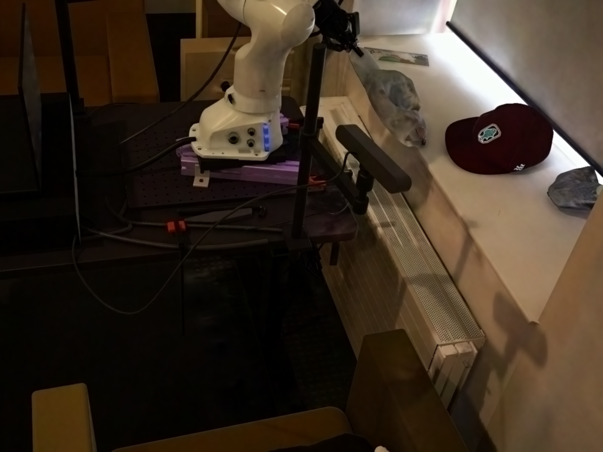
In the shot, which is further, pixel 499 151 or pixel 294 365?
pixel 294 365

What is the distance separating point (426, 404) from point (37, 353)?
133.1 centimetres

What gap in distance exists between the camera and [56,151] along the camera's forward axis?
1.545 meters

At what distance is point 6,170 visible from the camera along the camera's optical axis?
1.444 metres

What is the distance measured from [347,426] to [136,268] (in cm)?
117.9

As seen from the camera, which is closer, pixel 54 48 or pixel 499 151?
pixel 499 151

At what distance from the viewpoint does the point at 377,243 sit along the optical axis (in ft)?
5.983

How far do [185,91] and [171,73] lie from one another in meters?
1.084

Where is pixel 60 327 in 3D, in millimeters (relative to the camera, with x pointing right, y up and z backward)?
(-765, -324, -2228)

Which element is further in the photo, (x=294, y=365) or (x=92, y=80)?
(x=92, y=80)

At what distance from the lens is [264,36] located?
1434 millimetres

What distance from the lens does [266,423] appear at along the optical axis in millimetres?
1520

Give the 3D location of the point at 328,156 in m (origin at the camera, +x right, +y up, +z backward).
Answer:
(0.050, 0.130, -1.309)

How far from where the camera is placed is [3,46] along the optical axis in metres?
2.701

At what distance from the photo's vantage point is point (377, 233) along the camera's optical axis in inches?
71.67

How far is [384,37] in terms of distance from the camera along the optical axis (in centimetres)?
226.8

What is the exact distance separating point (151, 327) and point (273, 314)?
45.8 cm
